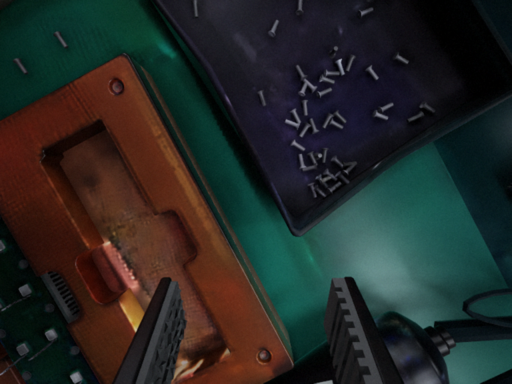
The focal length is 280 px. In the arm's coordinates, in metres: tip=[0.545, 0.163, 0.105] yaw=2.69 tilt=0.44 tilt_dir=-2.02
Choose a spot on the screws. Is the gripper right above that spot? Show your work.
Screws: pixel (315, 156)
Where the gripper would land: (256, 232)
Error right in the picture ≈ 0.043 m
Error up in the picture ≈ 0.056 m
Picture right, in the arm's axes = (cos(yaw), sin(yaw)) = (cos(2.69), sin(2.69)) = (-0.900, 0.436)
Picture up, in the arm's axes = (-sin(yaw), cos(yaw)) = (-0.436, -0.900)
Move = error right × picture right + error up × picture up = 0.043 × (-0.900, 0.436) + 0.056 × (-0.436, -0.900) = (-0.063, -0.032) m
Target = tip + move = (0.545, 0.163) + (-0.063, -0.032) = (0.482, 0.131) m
Distance to move = √((-0.063)² + (-0.032)²) = 0.071 m
Lined up (within 0.02 m)? 0.071 ≥ 0.02, so no
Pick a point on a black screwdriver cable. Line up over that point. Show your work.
Black screwdriver cable: pixel (503, 330)
Where the gripper would land: (256, 232)
Error right in the picture ≈ 0.157 m
Error up in the picture ≈ -0.056 m
Picture right, in the arm's axes = (cos(yaw), sin(yaw)) = (cos(2.69), sin(2.69)) = (-0.900, 0.436)
Picture up, in the arm's axes = (-sin(yaw), cos(yaw)) = (-0.436, -0.900)
Move = error right × picture right + error up × picture up = 0.157 × (-0.900, 0.436) + (-0.056) × (-0.436, -0.900) = (-0.117, 0.119) m
Target = tip + move = (0.545, 0.163) + (-0.117, 0.119) = (0.428, 0.282) m
Distance to move = √((-0.117)² + 0.119²) = 0.167 m
Lined up already (within 0.02 m)? 0.167 ≥ 0.02, so no
